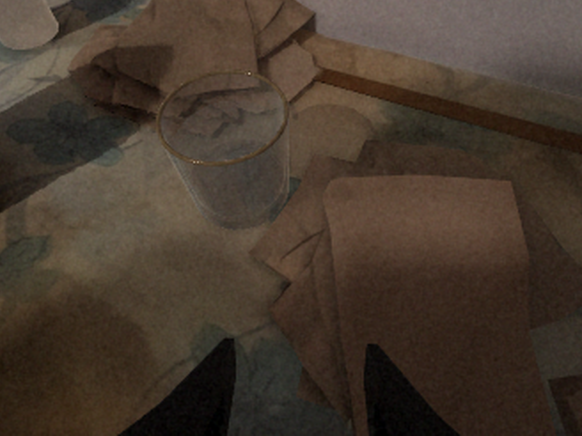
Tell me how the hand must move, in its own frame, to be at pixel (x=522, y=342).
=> The gripper should go 13.8 cm to the right, 8.8 cm down and 10.3 cm forward.
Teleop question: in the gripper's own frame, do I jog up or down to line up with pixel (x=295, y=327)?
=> Move down.
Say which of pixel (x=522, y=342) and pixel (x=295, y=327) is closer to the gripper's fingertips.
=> That would be pixel (x=295, y=327).
